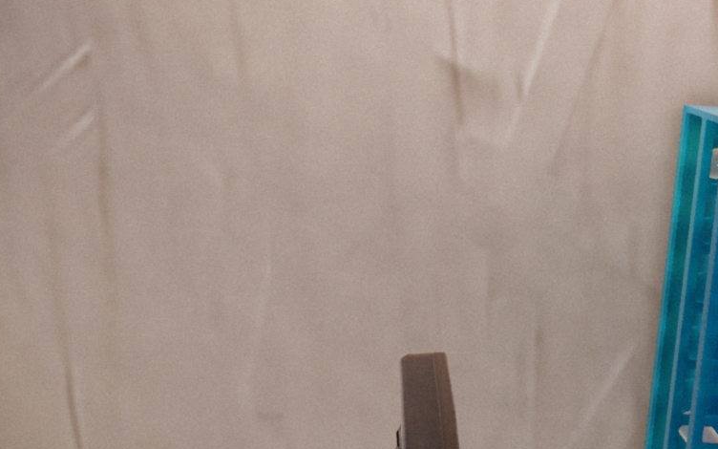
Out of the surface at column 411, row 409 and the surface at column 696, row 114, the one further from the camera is the surface at column 696, row 114.
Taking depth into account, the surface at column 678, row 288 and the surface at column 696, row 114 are 7 centimeters apart.
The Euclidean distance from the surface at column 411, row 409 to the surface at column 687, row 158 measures 33 centimeters.
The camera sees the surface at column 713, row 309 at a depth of 39 centimeters.
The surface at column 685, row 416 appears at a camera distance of 43 centimeters.
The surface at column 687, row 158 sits 44 centimeters from the camera.
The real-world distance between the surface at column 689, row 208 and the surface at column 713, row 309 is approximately 6 centimeters.
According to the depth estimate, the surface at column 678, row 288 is 45 centimeters from the camera.
